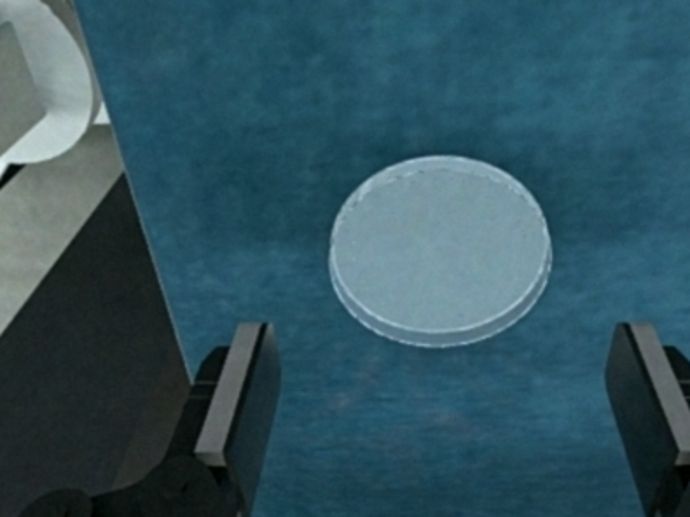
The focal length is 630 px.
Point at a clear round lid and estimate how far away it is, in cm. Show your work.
Pixel: (442, 247)
Edges: (330, 250), (552, 250)
Apparent size = 552 - 330 = 222 px
True size: about 6.3 cm
Distance = focal length * true size / apparent size = 630 * 6.3 / 222 = 17.9 cm
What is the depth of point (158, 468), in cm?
11.1
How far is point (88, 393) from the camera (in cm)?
45.9
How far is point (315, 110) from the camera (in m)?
0.156
